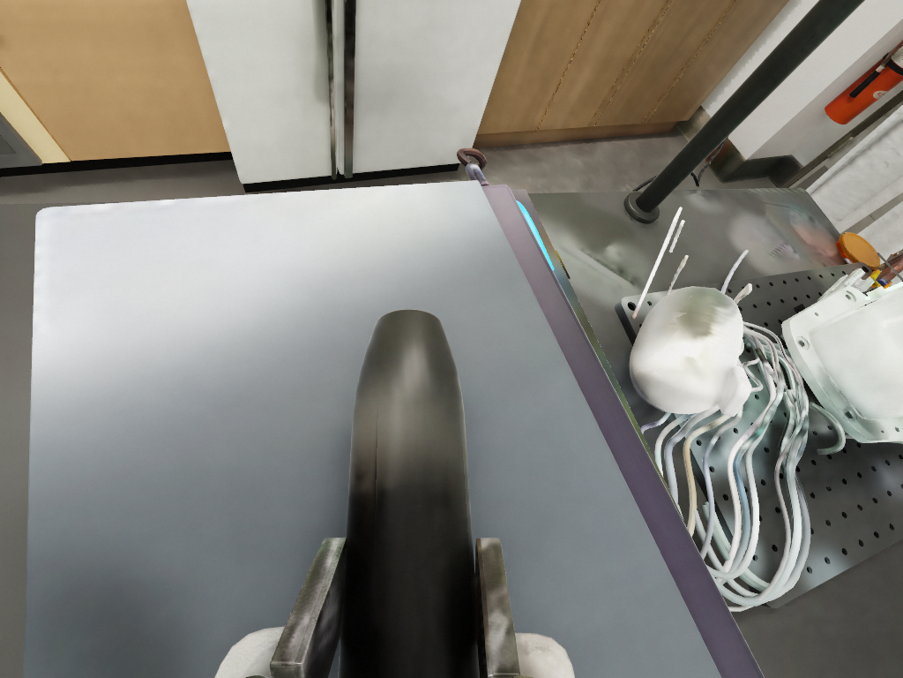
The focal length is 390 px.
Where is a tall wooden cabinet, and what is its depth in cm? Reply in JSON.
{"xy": [611, 18], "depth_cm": 140.5}
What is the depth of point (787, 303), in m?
0.492
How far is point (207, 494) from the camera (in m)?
0.151
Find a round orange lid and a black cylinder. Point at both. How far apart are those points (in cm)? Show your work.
Round orange lid: at (867, 252), depth: about 60.3 cm
Black cylinder: at (399, 484), depth: about 10.9 cm
Offset across the image: about 68.8 cm
Depth offset = 60.3 - 10.9 = 49.4 cm
Straight-line distance = sqrt(offset across the image^2 + depth offset^2) = sqrt(68.8^2 + 49.4^2) = 84.7 cm
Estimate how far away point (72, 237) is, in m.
0.181
